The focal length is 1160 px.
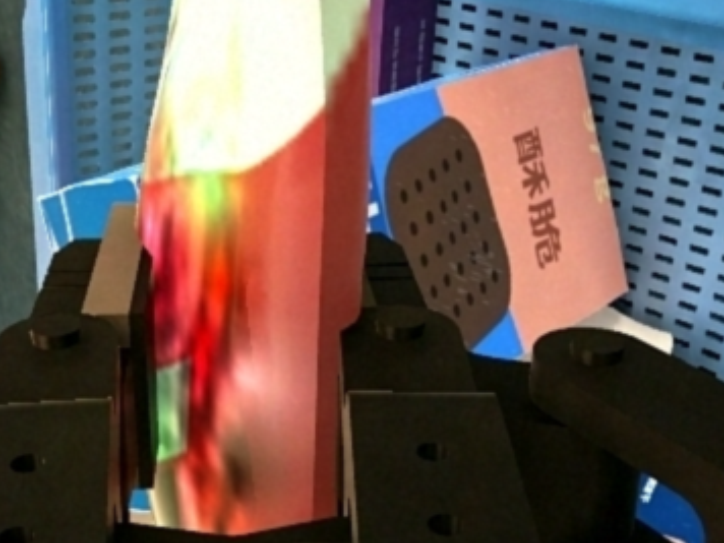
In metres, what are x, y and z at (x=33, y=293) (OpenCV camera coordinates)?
(-0.214, 0.015, 0.744)

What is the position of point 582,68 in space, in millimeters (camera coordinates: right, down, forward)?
(80, -74, 431)

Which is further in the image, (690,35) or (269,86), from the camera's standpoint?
(690,35)

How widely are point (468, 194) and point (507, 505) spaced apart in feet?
0.990

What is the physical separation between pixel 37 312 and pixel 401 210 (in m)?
0.232

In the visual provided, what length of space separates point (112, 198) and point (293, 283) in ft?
0.625

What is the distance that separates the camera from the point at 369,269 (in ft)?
0.468

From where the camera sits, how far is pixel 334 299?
11.4cm

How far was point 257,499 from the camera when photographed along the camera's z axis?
0.124 meters

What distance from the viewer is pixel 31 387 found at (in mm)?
104

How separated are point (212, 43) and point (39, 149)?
39.9 centimetres

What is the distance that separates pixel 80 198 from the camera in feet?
0.989

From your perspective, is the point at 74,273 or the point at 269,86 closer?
the point at 269,86

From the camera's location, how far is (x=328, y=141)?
0.348 ft

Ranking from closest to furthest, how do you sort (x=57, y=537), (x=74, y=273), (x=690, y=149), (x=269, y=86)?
1. (x=57, y=537)
2. (x=269, y=86)
3. (x=74, y=273)
4. (x=690, y=149)

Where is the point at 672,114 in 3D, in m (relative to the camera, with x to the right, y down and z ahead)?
(0.107, -0.054, 0.414)

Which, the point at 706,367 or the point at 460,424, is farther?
the point at 706,367

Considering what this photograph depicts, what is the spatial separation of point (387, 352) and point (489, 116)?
285 millimetres

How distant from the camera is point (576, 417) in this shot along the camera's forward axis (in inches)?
4.26

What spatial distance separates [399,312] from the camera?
0.117 meters

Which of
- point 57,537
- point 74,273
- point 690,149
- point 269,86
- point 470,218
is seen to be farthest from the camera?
point 690,149

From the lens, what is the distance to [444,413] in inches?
3.64

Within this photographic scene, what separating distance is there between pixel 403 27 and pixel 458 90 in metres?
0.084
